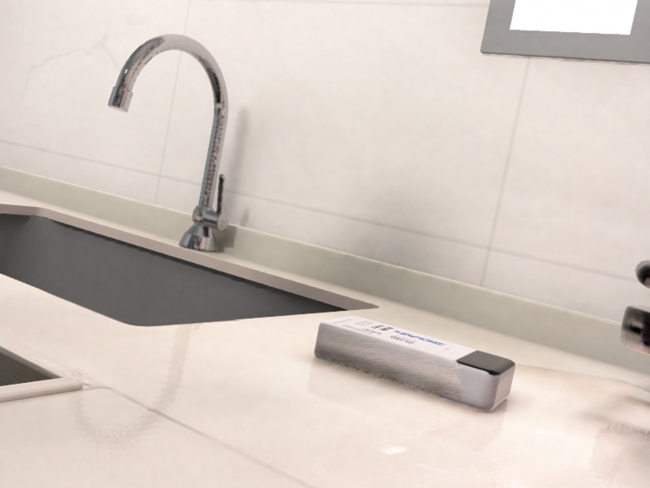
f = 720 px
> Is pixel column 327, row 257 more remote from the camera than the white power bank located at column 458, row 379? Answer yes or no.
Yes
> Taking depth into account, what's the distance between pixel column 449, row 124 and the white power bank located at column 458, row 379, in cm?
50.0 cm
> Estimate the distance that separates pixel column 38, row 329 and pixel column 327, row 257. I need it in cm.
55.7 cm
> I need to know if pixel column 38, row 329 is closer than 20 cm to the camera. Answer yes or no.
No
> Which is at a greater distance from the camera, pixel column 604, row 268 or pixel column 577, row 376?
Pixel column 604, row 268
> Could you work out the distance between pixel column 469, row 14 and pixel column 504, row 186, in cm?
22.9 cm
> How far back from the lens is pixel column 469, row 14, in cm?
93.2 cm
> Compute the norm of the vector from pixel column 604, row 268 to pixel column 577, row 376. I need it in cm.
18.3 cm
